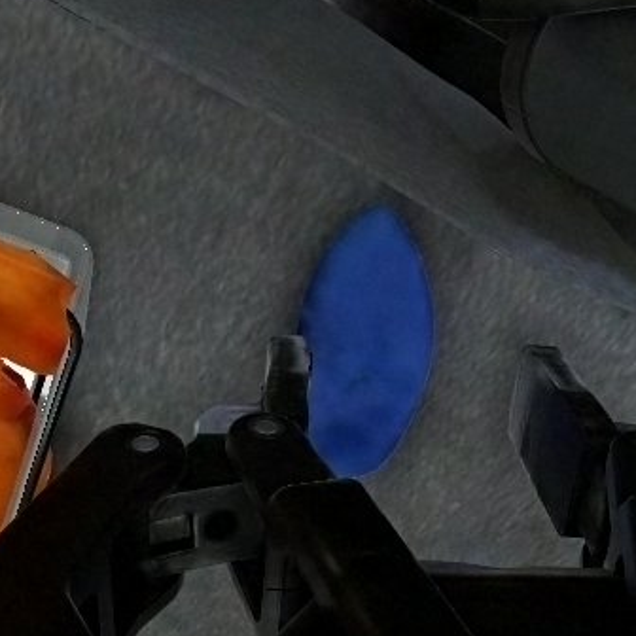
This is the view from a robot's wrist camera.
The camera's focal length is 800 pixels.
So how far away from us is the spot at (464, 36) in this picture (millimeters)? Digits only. 869
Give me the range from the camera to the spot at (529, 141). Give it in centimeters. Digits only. 18.1
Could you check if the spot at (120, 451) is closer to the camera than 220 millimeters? yes
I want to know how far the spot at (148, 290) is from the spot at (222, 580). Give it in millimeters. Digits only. 86
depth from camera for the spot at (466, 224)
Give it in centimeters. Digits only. 18.2
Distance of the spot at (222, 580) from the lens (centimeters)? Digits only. 21.5
